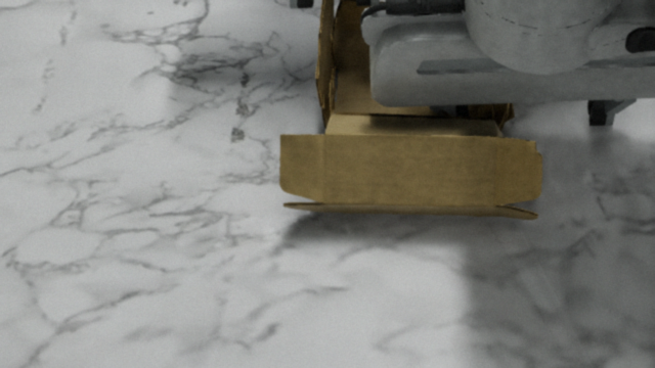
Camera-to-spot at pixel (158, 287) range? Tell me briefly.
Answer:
Depth: 32.5 inches.
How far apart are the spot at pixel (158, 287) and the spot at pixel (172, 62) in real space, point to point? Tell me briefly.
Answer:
Around 8.1 inches, point to point.
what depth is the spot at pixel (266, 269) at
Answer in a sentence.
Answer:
That's 32.8 inches.
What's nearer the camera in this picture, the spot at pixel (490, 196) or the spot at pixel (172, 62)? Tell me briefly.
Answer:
The spot at pixel (490, 196), by the look of it.
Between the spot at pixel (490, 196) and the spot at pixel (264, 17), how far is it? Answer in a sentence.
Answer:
I'd say 10.2 inches.
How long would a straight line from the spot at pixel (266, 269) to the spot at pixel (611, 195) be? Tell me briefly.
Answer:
Approximately 8.7 inches.
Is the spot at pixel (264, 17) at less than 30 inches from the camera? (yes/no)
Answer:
No
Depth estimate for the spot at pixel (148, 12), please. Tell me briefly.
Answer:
39.8 inches from the camera.
